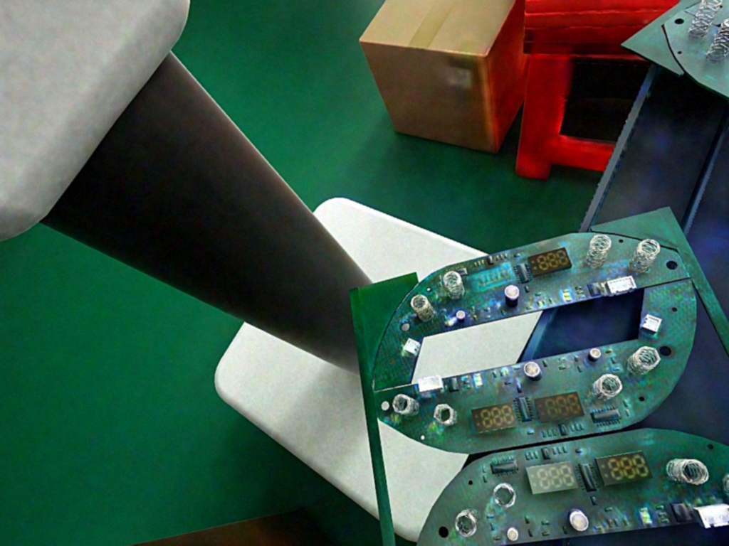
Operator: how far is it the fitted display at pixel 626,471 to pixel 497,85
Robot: About 95.1 centimetres.
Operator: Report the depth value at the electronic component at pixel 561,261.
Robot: Looks like 22.6 centimetres.
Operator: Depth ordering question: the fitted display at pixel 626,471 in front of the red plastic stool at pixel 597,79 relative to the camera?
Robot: yes
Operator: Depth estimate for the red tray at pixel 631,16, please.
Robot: Around 69.0 centimetres.
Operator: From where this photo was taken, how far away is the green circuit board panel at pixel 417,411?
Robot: It's roughly 22.3 centimetres from the lens.
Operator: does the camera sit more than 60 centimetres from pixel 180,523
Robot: yes
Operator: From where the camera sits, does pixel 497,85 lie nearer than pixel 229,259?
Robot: no
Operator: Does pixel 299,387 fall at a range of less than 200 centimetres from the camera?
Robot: yes
